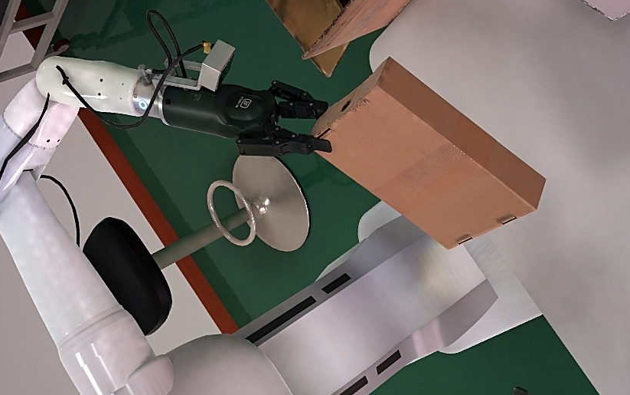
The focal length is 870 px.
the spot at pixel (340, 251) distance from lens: 2.9 metres.
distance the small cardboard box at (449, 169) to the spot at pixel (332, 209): 1.8 metres.
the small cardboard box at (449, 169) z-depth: 1.0 metres.
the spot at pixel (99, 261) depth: 2.7 metres.
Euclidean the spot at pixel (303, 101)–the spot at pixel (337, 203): 1.6 metres.
